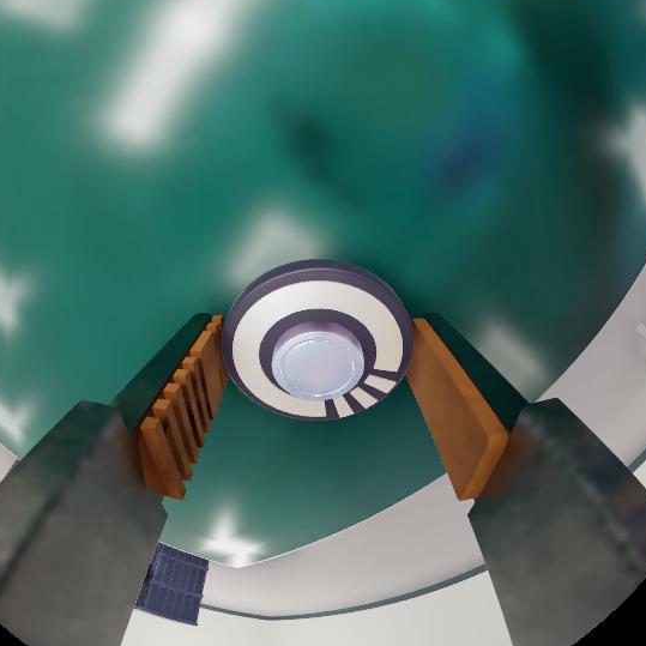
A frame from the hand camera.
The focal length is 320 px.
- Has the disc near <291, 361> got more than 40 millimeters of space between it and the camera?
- Yes.
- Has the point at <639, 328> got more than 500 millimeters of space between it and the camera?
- Yes.
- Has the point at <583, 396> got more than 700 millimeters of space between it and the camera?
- Yes.
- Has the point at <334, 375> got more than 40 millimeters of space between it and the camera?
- Yes.
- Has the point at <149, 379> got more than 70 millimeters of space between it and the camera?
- No.
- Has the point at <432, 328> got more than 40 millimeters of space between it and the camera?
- Yes.
